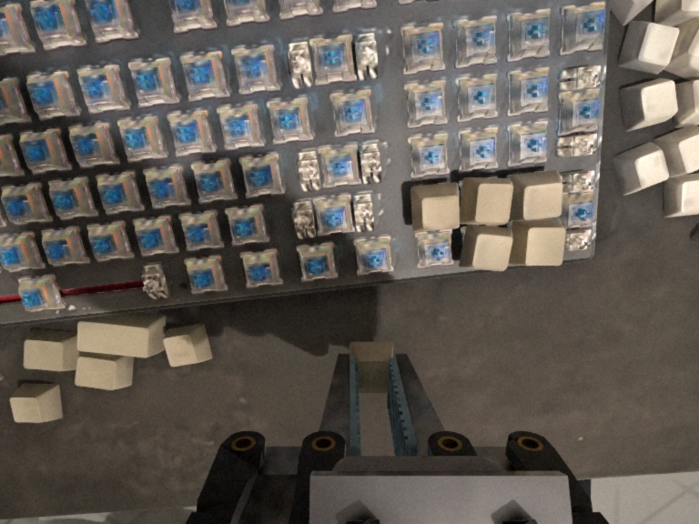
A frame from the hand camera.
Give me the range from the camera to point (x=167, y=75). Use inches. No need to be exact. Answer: 6 inches.
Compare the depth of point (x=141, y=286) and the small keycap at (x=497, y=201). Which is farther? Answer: Point (x=141, y=286).
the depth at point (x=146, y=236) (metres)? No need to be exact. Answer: 0.18 metres.
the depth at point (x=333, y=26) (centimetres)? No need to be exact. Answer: 16 centimetres.
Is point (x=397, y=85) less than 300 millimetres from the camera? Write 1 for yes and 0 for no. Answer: 1
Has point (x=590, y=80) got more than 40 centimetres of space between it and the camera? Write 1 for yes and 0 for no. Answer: 0
